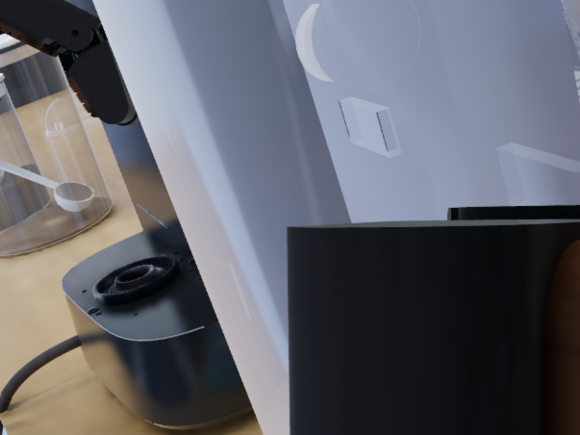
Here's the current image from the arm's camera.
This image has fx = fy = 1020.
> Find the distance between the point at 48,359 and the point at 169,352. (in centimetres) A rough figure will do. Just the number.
13
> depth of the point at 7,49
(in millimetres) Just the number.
799
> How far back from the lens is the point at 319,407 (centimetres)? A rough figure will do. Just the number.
4
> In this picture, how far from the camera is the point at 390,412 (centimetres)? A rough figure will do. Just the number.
4
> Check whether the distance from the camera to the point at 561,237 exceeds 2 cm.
Yep
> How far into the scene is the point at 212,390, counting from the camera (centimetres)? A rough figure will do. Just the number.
44
